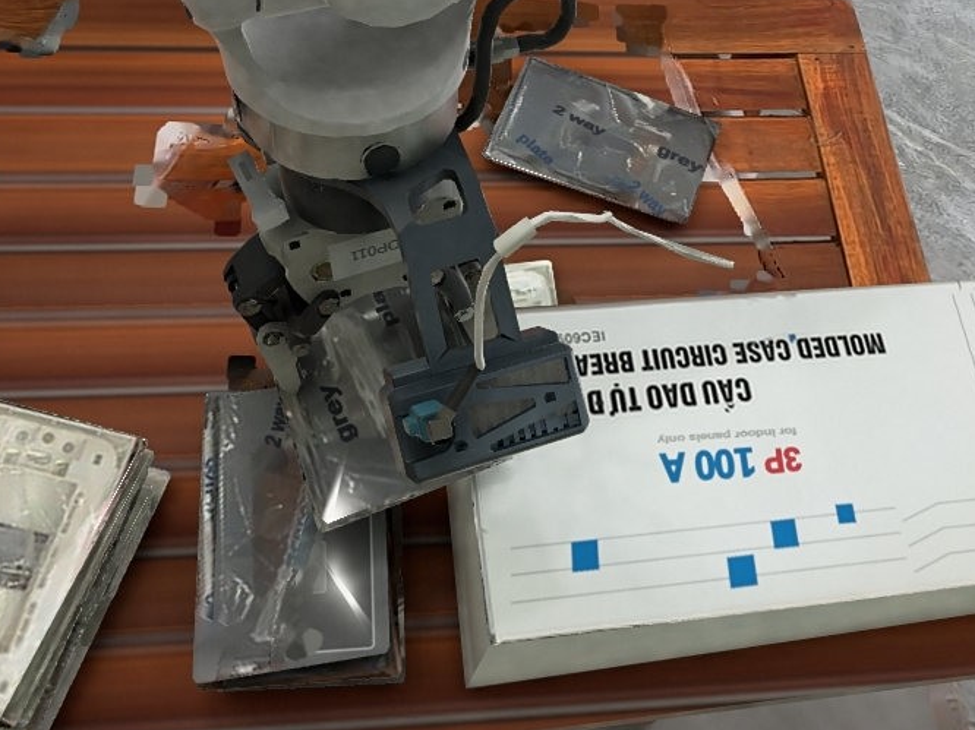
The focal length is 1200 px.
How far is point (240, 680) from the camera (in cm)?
52.4
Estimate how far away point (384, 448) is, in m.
0.518
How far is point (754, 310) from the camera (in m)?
0.596
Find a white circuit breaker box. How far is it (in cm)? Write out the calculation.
Position in the image: (852, 413)
Edge pixels: (740, 294), (791, 640)
Size in pixels = √((791 − 740)² + (640 − 294)²) = 350 px
Real size ≈ 16.8 cm
Depth = focal length × real size ÷ size in pixels = 1200 × 16.8 ÷ 350 = 57.6 cm
